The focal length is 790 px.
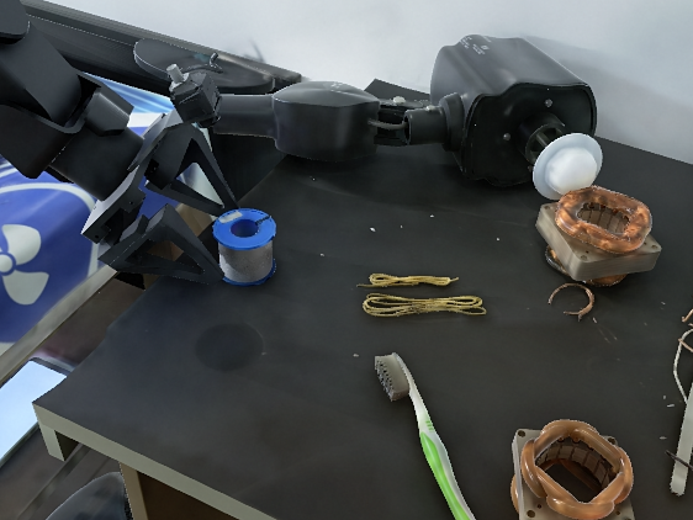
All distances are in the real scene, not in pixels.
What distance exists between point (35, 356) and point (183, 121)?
0.57m

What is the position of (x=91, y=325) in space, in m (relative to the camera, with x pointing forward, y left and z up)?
(1.043, 0.334, -0.087)

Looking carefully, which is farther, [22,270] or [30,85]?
[22,270]

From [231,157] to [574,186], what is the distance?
1.556ft

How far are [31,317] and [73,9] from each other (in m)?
0.52

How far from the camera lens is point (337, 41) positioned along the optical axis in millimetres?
915

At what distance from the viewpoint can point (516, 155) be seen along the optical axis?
725 millimetres

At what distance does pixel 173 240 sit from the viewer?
56.5 centimetres

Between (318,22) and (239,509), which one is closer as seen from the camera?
(239,509)

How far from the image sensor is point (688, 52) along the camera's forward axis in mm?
750

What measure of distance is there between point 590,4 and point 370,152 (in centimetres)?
25.7

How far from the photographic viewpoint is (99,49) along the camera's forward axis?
101.3 cm

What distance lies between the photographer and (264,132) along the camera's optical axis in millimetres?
738

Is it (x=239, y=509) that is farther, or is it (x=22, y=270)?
(x=22, y=270)

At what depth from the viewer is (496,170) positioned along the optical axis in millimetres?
729

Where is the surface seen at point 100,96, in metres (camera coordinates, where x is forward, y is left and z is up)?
(0.569, 0.176, 0.117)

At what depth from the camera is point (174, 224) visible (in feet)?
1.83

